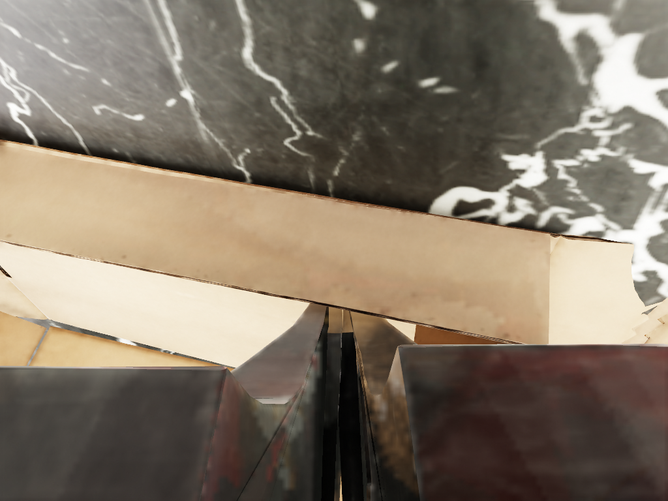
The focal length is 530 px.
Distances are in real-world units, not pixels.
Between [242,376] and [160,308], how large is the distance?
0.454ft

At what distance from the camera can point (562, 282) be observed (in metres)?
0.136

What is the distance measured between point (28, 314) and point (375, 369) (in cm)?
23.3

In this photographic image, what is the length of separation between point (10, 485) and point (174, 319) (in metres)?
0.190

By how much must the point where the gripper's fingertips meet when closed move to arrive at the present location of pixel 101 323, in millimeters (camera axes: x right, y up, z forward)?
(-109, -26, 98)

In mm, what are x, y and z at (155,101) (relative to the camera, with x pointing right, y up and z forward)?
(-42, 35, 125)

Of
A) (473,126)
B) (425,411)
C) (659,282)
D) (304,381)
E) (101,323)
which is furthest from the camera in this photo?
(101,323)

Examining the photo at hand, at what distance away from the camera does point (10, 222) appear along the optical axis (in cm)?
13.0

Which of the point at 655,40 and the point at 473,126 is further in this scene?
the point at 473,126

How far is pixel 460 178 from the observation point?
11.9 centimetres

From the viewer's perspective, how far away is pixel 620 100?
95 millimetres

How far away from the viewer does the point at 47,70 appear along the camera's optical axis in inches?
4.94

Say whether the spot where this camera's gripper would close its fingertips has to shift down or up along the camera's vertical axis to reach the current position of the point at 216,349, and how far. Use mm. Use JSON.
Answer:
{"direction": "down", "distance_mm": 36}

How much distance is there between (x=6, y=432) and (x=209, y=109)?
0.099m

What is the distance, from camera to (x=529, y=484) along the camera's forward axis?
0.032 metres

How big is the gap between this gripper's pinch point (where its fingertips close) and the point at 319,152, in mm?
36

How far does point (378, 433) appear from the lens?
58 millimetres

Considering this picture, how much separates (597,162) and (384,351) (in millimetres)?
58

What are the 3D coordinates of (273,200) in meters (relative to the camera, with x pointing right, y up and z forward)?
(-0.015, 0.012, 0.132)

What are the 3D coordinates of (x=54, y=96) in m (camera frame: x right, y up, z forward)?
(-0.069, 0.038, 0.132)

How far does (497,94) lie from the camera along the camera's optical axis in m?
0.100

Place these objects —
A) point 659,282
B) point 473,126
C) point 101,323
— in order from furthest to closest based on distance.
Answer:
1. point 101,323
2. point 659,282
3. point 473,126

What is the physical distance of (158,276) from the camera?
187mm

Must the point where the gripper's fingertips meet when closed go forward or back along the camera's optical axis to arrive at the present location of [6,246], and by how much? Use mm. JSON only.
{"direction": "forward", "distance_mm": 55}

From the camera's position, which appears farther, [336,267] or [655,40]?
[336,267]

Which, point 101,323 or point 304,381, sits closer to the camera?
point 304,381

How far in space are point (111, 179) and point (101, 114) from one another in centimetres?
1.6
